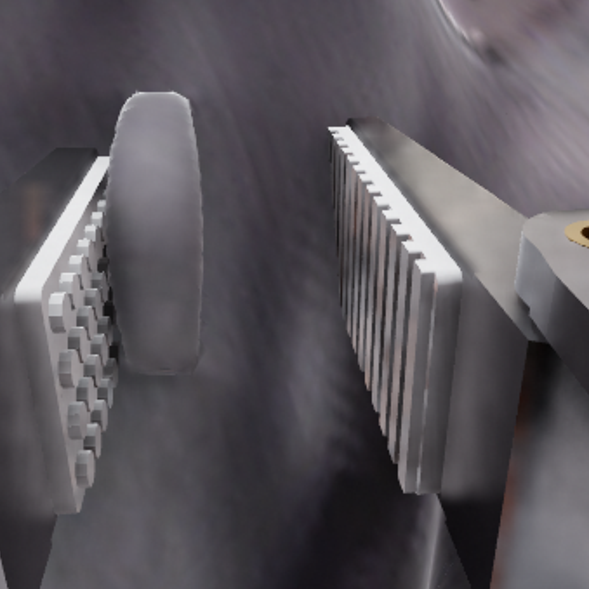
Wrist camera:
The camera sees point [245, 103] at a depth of 95 millimeters.
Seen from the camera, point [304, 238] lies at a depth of 96 millimeters.
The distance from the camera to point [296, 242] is 95 millimeters.
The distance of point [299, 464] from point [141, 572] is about 23 millimeters.
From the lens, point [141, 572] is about 78 millimeters away.
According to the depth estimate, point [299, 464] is 89 millimeters from the camera.
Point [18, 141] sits 88 millimeters from the camera.
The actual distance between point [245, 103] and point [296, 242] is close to 20 millimeters.
